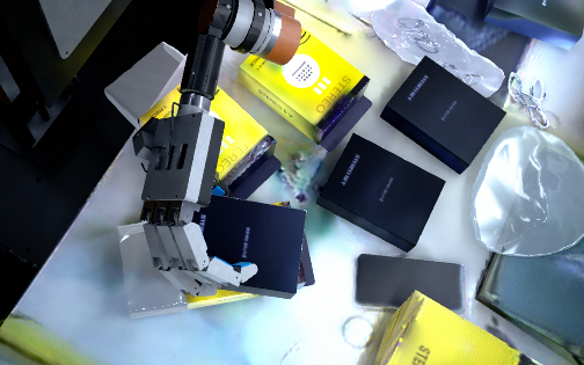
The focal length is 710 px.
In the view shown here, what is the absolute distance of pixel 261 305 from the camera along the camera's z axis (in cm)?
110.1

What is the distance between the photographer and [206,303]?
1.063 metres

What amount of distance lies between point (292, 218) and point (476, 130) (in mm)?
373

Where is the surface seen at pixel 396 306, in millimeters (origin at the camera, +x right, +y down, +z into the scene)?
(164, 194, 1112)

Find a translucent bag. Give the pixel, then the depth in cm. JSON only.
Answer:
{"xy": [519, 175], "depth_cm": 114.8}

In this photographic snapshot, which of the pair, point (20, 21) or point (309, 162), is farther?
point (309, 162)

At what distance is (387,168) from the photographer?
1.145 metres

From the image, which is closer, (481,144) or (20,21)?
(20,21)

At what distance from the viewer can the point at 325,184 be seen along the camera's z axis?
1.178 metres

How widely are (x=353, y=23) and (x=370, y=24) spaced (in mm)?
30

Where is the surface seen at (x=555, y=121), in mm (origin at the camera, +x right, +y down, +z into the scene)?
(470, -110, 1267)

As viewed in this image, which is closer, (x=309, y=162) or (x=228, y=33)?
(x=228, y=33)

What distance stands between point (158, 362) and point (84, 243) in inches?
8.50

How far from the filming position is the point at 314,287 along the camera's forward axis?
1.120m

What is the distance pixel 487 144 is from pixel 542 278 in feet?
0.823

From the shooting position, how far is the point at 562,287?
1.130 meters

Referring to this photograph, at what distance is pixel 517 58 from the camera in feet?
4.263

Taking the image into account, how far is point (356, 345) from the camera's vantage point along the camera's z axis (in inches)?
43.22
